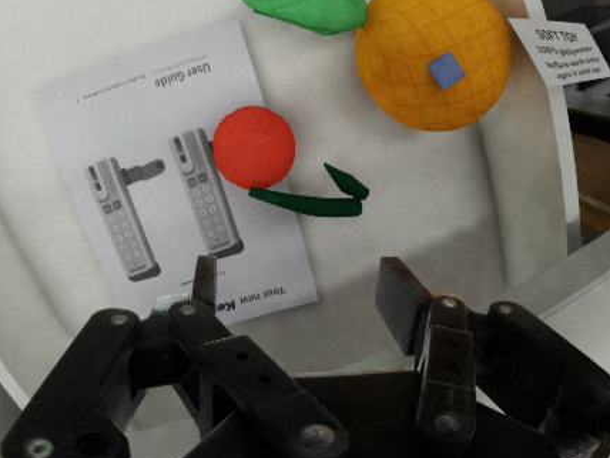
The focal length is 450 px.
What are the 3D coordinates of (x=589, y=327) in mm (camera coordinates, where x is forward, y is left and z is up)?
(204, -153, -54)

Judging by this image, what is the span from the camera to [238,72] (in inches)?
10.74

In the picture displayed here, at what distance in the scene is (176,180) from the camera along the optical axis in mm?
295

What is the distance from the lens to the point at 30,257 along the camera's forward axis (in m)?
0.298

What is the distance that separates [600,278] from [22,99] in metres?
0.372

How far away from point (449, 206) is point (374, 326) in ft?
0.381

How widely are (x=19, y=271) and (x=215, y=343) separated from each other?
10.58 inches

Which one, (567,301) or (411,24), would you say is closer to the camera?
(567,301)

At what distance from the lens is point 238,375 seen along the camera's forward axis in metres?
0.087

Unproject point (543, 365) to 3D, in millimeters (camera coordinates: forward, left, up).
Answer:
(107, -66, -38)

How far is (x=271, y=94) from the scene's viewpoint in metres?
0.289

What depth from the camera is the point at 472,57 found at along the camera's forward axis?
8.45 inches

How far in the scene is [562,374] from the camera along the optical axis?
0.329ft

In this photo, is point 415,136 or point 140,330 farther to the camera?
point 415,136

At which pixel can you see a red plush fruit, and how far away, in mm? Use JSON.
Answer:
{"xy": [254, 153], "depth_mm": 250}

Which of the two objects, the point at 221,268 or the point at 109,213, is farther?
the point at 221,268

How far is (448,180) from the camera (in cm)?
33.6

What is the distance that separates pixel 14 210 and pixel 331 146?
9.46 inches
